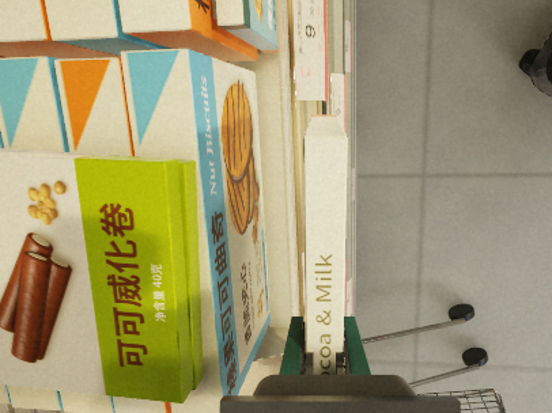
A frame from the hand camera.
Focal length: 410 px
How far back from the lens is the spot at pixel (510, 86) in centimetres? Leave out the unit.
Answer: 134.1
Estimate how far from the lens the spot at pixel (297, 319) is. Answer in centimetres. Leave out the unit.
Answer: 14.0
Camera-to-spot at pixel (333, 139) range in centimetres? Leave out the unit.
Answer: 10.4
Could you tell me how far apart the spot at pixel (341, 257) and the spot at pixel (510, 86) really are in centimetres? Leave out the unit.
Answer: 151.7
Let me know the depth of the spot at pixel (360, 88). Answer in centimetres. Leave out the unit.
Answer: 144.9
How far is the spot at pixel (490, 165) from me, looking through this camera in centimetres? Leave out the unit.
Answer: 140.9
